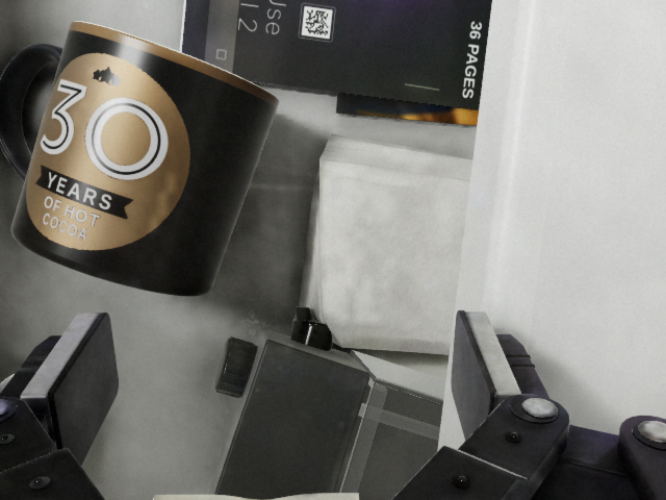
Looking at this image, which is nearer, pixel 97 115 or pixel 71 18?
pixel 97 115

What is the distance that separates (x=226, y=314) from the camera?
1.209 feet

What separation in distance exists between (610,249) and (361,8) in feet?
0.71

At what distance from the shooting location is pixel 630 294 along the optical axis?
0.603ft

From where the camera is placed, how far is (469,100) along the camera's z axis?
0.37 m

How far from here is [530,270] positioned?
180 mm

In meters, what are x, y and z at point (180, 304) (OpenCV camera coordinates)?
(-0.077, 0.027, 0.365)

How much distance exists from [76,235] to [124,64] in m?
0.07

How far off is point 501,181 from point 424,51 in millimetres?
200

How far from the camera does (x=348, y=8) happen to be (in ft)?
1.17

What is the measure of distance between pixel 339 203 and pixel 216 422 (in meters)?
0.13

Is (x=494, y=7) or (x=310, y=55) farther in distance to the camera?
(x=310, y=55)

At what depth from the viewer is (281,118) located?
36.3 centimetres

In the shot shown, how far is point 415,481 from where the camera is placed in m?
0.10

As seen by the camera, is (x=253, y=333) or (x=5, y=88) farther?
(x=253, y=333)

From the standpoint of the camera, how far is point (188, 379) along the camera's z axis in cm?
36.9

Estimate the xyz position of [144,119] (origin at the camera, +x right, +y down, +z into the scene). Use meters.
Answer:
(-0.070, -0.048, 0.268)

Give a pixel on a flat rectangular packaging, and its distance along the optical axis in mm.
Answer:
(365,104), 364 mm
